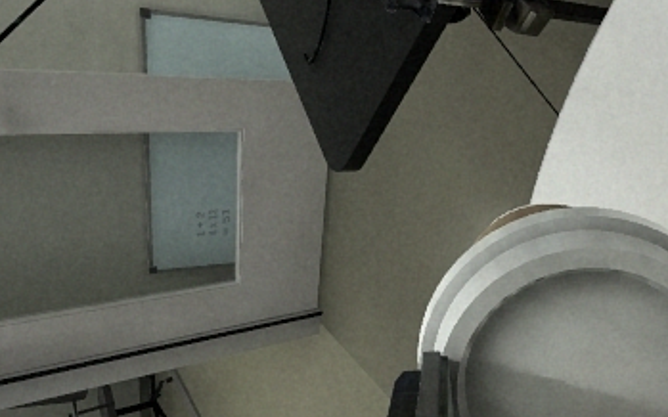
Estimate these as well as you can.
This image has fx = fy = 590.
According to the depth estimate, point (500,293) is 14.0 centimetres from the camera.
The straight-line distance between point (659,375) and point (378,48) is 36.3 centimetres.
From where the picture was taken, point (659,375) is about 13.9 centimetres away.
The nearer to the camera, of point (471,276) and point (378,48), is point (471,276).
